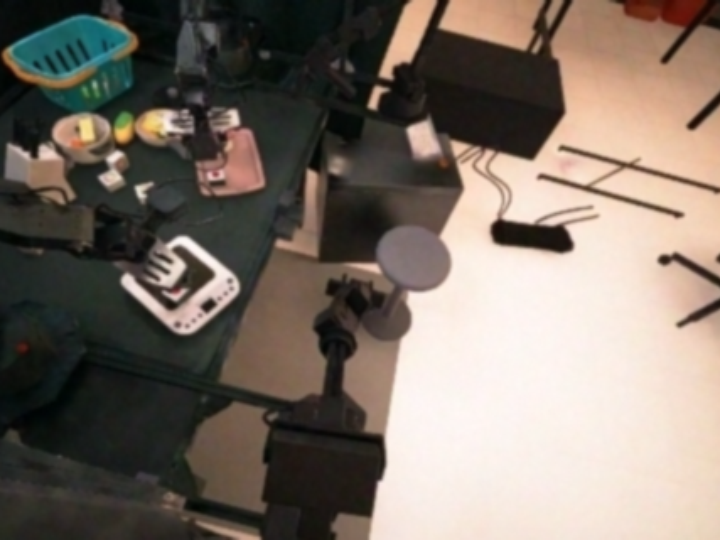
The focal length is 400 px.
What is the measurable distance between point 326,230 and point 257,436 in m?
0.788

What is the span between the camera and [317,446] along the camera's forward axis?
33.0 cm

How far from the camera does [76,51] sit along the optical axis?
103.7 centimetres

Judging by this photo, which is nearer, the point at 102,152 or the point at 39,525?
the point at 39,525

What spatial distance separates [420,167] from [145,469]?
4.021 feet

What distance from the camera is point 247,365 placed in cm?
149.1

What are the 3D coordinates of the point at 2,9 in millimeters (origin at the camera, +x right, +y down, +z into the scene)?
(-845, -616, 931)

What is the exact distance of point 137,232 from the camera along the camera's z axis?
0.536m

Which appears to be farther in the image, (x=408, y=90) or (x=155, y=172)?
(x=408, y=90)

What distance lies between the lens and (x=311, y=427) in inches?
13.91

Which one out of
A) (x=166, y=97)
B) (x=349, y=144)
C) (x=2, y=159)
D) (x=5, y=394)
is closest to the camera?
(x=5, y=394)

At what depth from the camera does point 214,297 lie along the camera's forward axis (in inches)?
30.13

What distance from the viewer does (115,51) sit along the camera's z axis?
96.4 centimetres

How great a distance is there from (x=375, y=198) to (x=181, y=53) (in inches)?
32.77

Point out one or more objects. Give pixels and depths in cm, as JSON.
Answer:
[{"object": "pot", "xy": [68, 129], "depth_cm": 93.1}]

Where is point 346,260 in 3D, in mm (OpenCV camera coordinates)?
(-61, -41, 1778)

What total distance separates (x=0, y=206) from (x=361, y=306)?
0.437 meters

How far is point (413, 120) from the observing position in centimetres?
115.5
